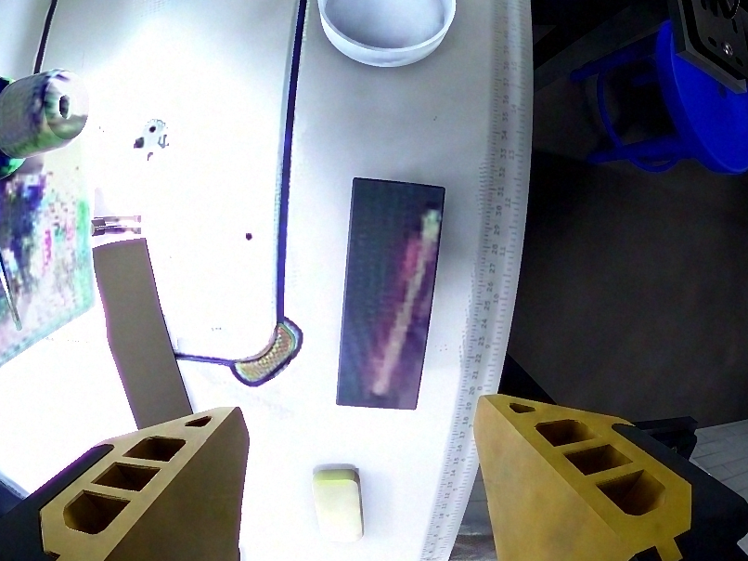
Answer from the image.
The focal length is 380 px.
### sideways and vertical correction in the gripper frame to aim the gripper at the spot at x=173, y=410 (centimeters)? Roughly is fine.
11 to the left, then 8 down

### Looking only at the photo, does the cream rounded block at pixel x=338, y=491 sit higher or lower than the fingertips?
lower

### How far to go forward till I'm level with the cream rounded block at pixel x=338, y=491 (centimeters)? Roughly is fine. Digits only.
6

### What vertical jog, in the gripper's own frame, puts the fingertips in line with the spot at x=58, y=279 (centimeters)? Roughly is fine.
3 up

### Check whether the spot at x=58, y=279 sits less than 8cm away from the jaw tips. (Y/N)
N

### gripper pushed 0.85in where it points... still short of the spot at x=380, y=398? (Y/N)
Y

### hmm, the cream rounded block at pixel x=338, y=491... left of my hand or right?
left

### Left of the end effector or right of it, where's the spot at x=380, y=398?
right

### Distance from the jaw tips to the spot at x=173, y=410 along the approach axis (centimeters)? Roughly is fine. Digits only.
8

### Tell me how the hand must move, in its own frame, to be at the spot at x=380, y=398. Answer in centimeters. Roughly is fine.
1 to the right, then 4 down, then 5 forward

